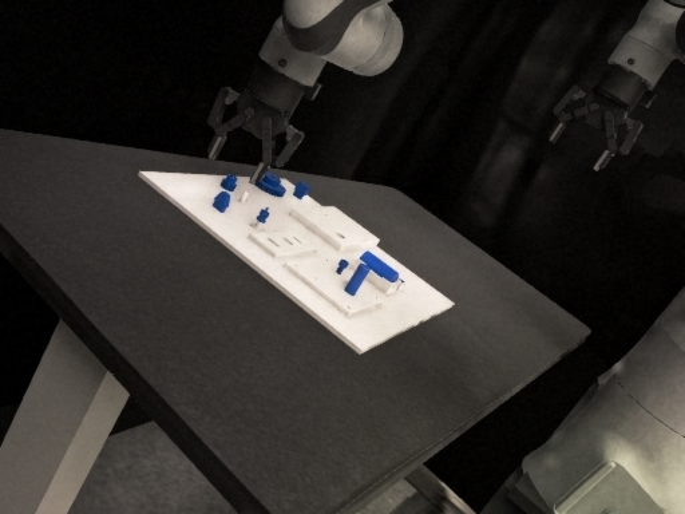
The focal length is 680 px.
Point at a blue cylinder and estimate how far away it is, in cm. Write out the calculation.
Pixel: (351, 288)
Endpoints: (348, 294), (365, 265)
Apparent size = sqrt((365 - 348)**2 + (294 - 265)**2) = 34 px
True size ~ 4.5 cm
Distance from the camera = focal length * true size / apparent size = 680 * 4.5 / 34 = 90.0 cm
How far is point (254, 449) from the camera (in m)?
0.532
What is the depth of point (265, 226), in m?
0.965
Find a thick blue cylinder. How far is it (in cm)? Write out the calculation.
Pixel: (389, 276)
Endpoints: (362, 254), (397, 280)
Apparent size = sqrt((397 - 362)**2 + (280 - 254)**2) = 44 px
True size ~ 6.3 cm
Distance from the camera = focal length * true size / apparent size = 680 * 6.3 / 44 = 97.4 cm
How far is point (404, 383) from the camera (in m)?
0.776
